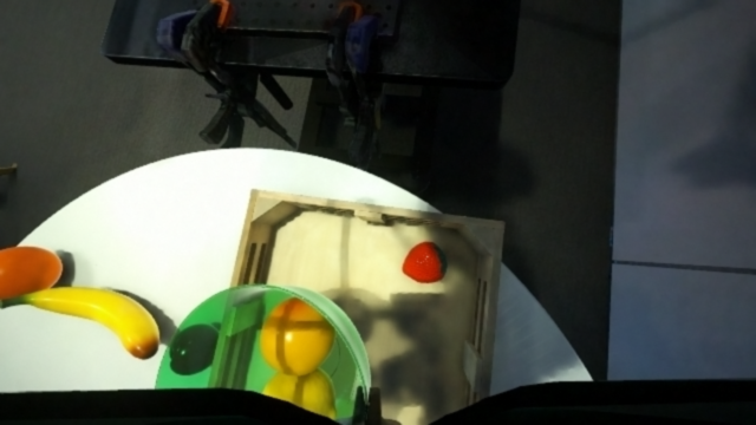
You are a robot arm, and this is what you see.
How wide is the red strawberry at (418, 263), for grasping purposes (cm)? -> It's about 4.4cm across.
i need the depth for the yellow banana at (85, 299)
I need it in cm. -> 30.6cm, roughly.
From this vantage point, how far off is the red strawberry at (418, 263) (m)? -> The depth is 0.255m.
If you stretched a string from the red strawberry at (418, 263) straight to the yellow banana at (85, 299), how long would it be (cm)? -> I'd say 42.1cm.
